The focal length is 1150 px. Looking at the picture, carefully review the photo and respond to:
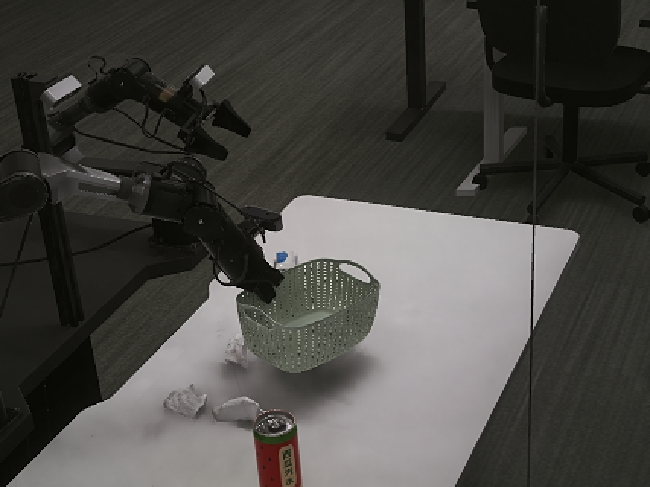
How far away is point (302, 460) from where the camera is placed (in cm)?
162.9

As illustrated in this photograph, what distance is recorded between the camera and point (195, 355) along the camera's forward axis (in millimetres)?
1888

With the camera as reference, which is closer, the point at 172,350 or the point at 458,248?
the point at 172,350

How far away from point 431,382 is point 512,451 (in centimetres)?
109.1

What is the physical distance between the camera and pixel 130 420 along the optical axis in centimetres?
174.0

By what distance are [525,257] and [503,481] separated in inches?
31.32

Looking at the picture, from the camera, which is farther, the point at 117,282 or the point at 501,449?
the point at 501,449

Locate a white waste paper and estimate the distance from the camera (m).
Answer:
[241, 411], 1.704 m

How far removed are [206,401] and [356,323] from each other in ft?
0.850

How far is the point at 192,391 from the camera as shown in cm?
176.9

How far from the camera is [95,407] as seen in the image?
1778 millimetres

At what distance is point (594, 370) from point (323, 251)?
3.901ft

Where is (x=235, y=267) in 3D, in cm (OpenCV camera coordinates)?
(-13.4, 3.5, 171.4)

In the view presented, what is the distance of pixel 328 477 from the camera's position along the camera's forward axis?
1593 millimetres

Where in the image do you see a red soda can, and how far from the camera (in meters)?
(276, 432), 1.457 meters

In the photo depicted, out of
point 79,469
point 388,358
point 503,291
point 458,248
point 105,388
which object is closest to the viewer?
point 79,469

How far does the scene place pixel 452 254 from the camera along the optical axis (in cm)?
213.0

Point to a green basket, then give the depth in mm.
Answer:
[286, 338], 1678 mm

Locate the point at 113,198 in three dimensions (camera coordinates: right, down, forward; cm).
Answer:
(-29.4, -6.2, 159.5)

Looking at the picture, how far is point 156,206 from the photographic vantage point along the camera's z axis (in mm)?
1605
